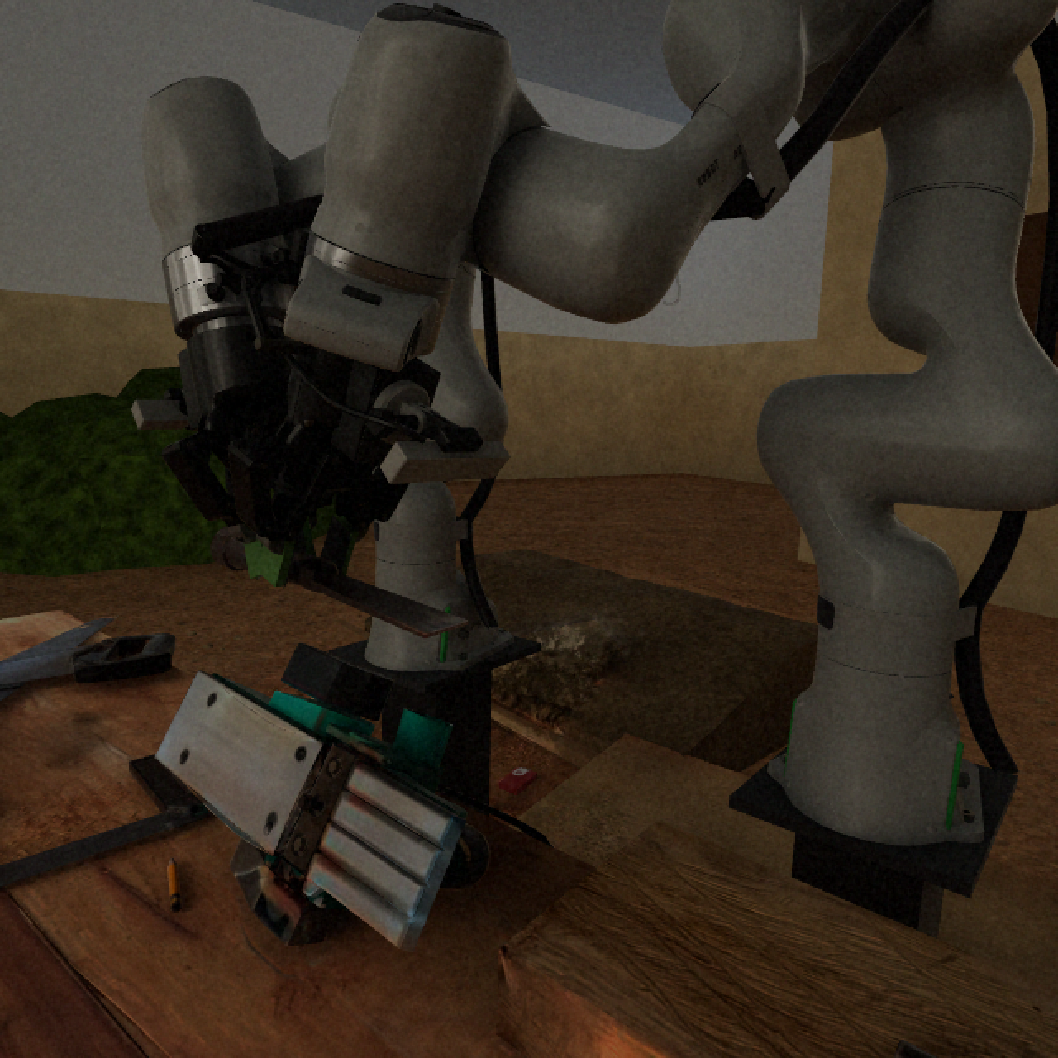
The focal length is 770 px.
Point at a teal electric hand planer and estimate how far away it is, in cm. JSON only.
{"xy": [371, 820], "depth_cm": 48.4}
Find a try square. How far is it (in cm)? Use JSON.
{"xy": [182, 807], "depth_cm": 66.0}
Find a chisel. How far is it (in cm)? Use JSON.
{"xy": [430, 622], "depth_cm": 46.8}
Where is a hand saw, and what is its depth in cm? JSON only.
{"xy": [90, 665], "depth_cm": 95.6}
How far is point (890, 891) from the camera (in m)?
0.690
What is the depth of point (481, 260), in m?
0.490
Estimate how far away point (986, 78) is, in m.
0.585
